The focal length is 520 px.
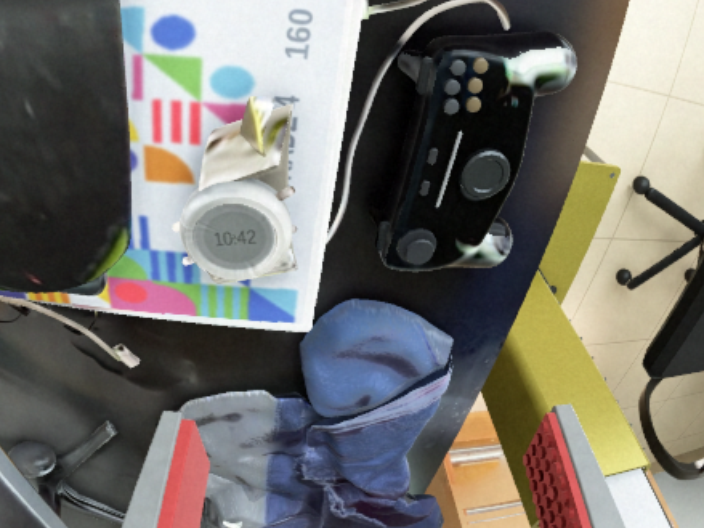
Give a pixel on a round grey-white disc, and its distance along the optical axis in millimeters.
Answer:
(222, 236), 177 millimeters

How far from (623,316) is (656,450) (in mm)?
760

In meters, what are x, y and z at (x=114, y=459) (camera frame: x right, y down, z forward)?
(-0.254, 0.219, 0.498)

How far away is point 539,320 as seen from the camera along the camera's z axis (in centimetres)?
80.0

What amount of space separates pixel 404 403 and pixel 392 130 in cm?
24.2

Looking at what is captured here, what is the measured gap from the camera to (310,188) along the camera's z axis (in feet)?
0.662

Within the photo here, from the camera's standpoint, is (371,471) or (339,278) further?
(371,471)

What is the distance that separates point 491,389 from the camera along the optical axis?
0.798 metres

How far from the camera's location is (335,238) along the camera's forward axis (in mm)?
352

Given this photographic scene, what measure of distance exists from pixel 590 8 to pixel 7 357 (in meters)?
0.532

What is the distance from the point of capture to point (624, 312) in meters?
1.654

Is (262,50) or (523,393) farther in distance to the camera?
(523,393)

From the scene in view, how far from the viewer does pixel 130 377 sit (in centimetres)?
41.6

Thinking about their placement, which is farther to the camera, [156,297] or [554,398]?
[554,398]

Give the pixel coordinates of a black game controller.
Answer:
[489, 109]

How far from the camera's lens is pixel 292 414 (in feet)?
1.454

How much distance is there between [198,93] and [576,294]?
158.5cm

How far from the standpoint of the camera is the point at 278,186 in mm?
198

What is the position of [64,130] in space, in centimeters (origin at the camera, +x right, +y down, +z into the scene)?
(-10.1, -4.5, 15.8)
